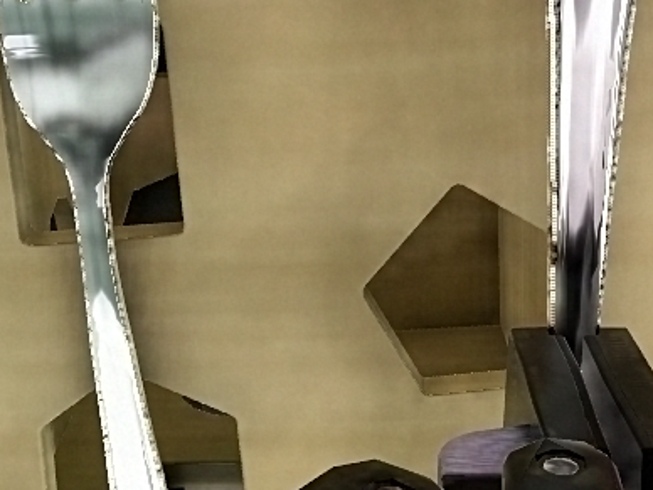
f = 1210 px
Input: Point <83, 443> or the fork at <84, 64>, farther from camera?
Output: point <83, 443>
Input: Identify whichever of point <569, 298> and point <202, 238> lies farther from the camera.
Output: point <202, 238>
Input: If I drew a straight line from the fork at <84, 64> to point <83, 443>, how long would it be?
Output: 127 millimeters
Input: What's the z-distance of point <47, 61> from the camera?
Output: 192 millimeters
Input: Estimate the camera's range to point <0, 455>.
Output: 219 millimeters
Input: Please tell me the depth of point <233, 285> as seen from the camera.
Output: 207 millimeters
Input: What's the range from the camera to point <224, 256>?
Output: 205 millimeters
